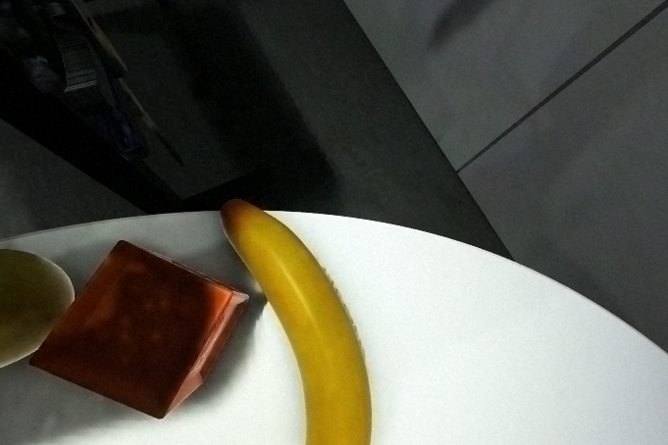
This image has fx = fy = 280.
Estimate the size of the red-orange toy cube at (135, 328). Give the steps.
True size: about 7.4 cm
Opposite edges: (74, 299), (212, 364)
Size in pixels = sqrt((212 - 74)^2 + (364 - 299)^2) = 153 px
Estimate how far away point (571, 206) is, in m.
0.799
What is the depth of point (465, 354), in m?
0.195
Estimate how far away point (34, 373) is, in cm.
14.6
